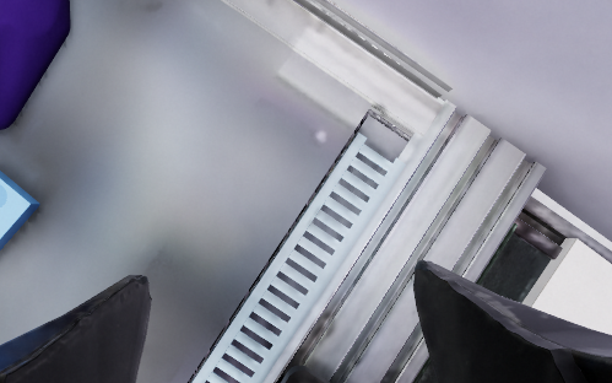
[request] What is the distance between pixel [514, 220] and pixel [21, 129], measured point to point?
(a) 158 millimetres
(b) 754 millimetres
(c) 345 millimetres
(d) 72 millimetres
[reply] c
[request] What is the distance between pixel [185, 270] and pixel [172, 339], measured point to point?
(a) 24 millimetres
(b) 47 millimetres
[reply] b
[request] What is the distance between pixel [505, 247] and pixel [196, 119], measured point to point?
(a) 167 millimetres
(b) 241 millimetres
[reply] b
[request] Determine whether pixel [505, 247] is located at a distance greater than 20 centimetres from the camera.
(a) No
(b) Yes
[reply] b
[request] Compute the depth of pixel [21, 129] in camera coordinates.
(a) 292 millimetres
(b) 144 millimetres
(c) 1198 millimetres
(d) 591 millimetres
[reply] a
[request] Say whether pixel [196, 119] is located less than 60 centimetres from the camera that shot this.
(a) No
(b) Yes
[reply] b
